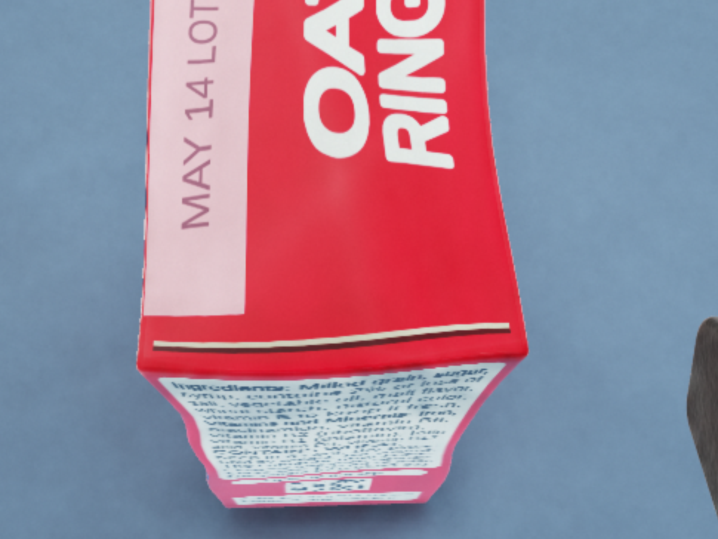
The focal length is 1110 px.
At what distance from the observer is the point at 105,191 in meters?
0.246

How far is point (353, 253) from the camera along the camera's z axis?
0.110 m

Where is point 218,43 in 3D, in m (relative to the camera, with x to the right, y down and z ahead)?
(-0.015, -0.024, 0.118)

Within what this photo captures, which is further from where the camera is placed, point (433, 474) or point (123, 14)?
point (123, 14)

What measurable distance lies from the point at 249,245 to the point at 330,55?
0.074 feet

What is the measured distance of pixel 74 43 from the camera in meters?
0.257

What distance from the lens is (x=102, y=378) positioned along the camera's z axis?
23.2cm

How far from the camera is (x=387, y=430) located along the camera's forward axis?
0.143m

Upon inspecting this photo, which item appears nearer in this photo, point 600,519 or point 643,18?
point 600,519

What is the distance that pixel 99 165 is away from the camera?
248 mm

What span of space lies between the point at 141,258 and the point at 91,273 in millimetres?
11

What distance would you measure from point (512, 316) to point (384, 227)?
0.051ft

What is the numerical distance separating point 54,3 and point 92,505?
118mm

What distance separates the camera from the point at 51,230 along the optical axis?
0.795 feet

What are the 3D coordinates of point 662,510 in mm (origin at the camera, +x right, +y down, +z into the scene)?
(62, 49, 228)

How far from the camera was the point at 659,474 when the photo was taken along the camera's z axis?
0.755 ft

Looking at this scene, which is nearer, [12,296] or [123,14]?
[12,296]
